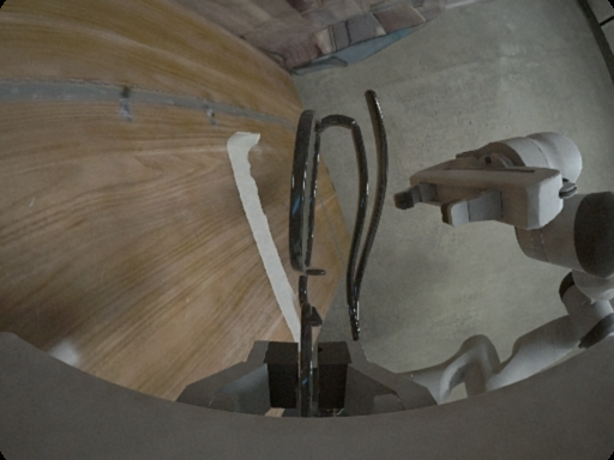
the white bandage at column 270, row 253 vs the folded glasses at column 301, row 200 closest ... The folded glasses
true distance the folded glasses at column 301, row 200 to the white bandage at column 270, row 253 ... 0.370 m
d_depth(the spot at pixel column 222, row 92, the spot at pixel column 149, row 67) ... 0.162 m
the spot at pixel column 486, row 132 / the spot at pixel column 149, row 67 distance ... 1.038 m
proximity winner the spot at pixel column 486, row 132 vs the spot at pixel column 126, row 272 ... The spot at pixel column 126, row 272
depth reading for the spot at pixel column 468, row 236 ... 0.890 m
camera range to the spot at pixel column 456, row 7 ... 0.659 m
